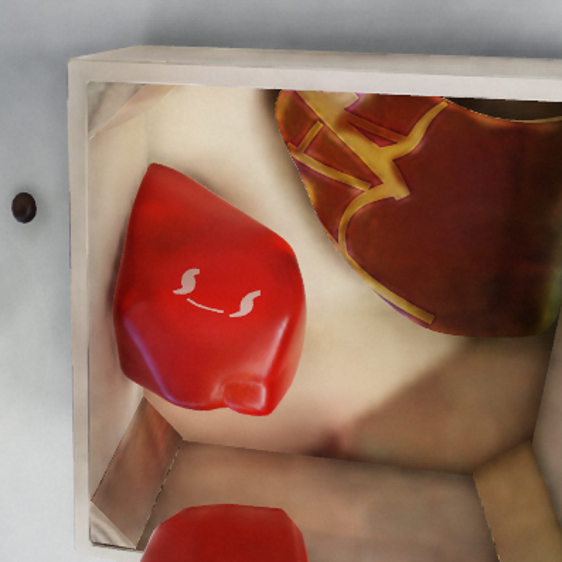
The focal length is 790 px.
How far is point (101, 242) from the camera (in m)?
0.20
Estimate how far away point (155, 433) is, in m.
0.25
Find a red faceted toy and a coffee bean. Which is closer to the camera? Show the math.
Red faceted toy: pixel (173, 295), depth ~ 19.6 cm
Coffee bean: pixel (23, 215), depth ~ 25.0 cm
Comparison: 19.6 < 25.0
Answer: red faceted toy
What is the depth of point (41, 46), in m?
0.24
